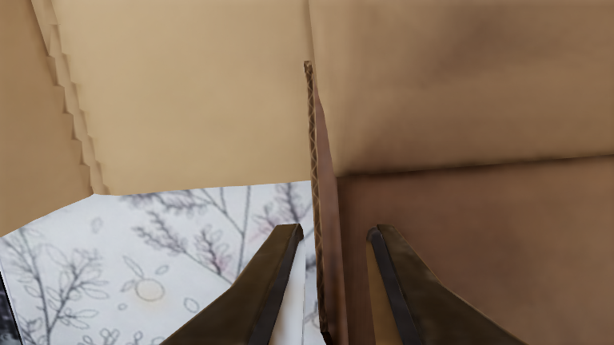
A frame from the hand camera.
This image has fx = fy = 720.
**farther from camera: pixel (598, 100) or pixel (293, 334)?**
Pixel (598, 100)

**I'd like to know which is nearer the camera: pixel (201, 258) or pixel (343, 301).**
Pixel (343, 301)

**i need the depth for pixel (550, 11)**
~6.7 inches

**What's the camera's distance to pixel (469, 153)?**
~7.6 inches

